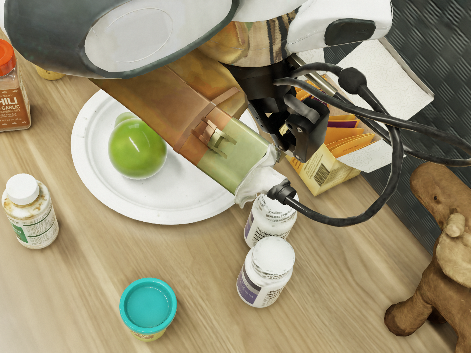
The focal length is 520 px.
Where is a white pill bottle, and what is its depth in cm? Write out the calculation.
Pixel: (253, 288)
Edges: (241, 269), (281, 291)
Size in pixels = √((281 − 241)² + (291 − 269)²) = 46 px
Actual size ≈ 4.4 cm
Distance = focal length × actual size ÷ size in pixels = 520 × 4.4 ÷ 46 = 49.7 cm
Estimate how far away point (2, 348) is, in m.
0.48
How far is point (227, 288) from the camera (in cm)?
54.2
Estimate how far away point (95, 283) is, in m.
0.52
